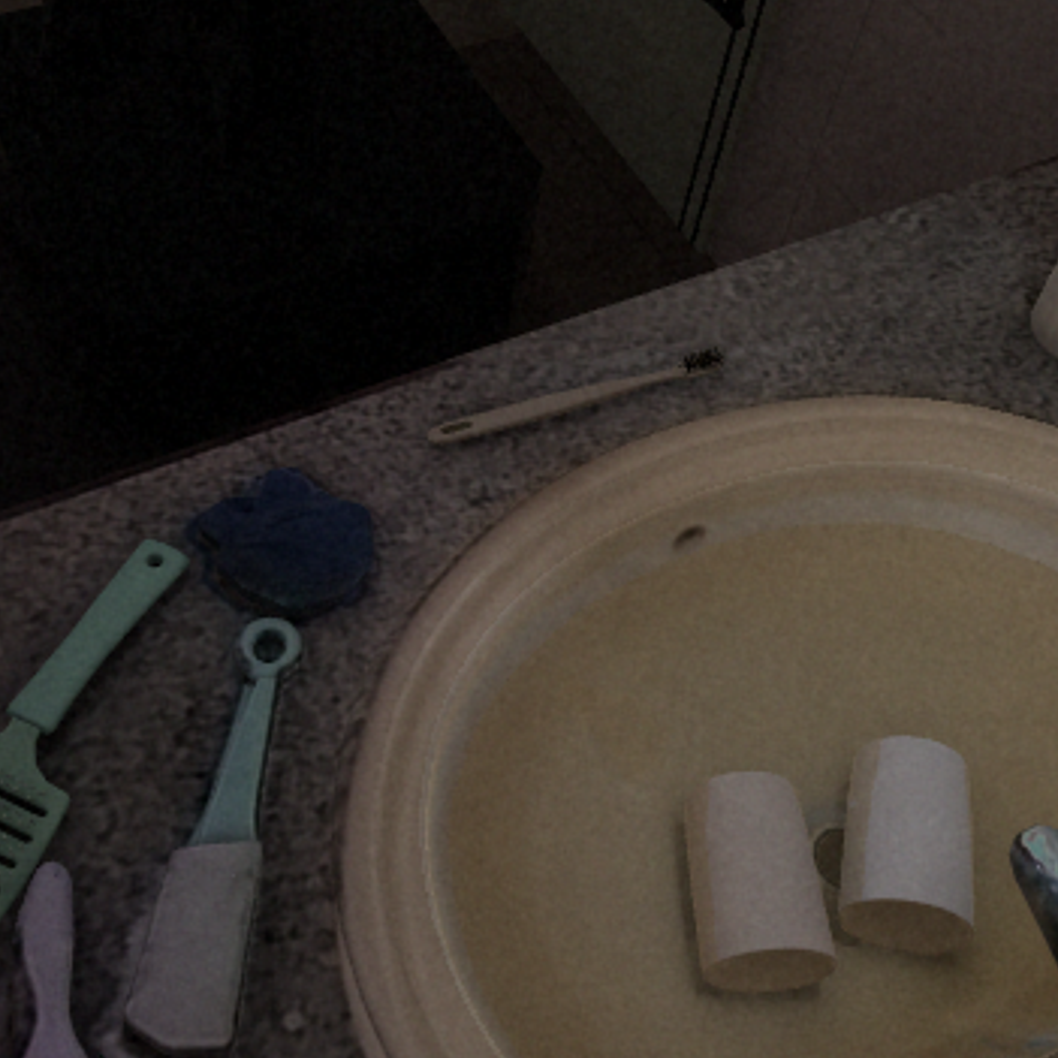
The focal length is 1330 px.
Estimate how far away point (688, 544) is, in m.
0.749
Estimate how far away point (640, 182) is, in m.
2.041
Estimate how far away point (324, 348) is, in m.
1.658
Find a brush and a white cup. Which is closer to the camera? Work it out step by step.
Brush: at (209, 947), depth ≈ 55.0 cm
White cup: at (905, 854), depth ≈ 64.7 cm
Comparison: 55.0 < 64.7
Answer: brush
